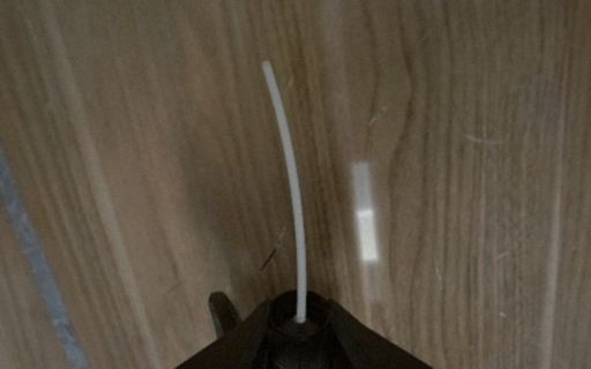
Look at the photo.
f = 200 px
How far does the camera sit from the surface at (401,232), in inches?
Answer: 4.8in
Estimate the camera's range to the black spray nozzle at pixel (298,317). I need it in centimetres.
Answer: 9.5cm
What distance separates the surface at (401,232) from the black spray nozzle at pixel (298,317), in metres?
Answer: 0.078m
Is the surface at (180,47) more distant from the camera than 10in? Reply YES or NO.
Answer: NO
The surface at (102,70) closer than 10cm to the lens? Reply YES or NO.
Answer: NO
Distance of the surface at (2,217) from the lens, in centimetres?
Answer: 15.8cm
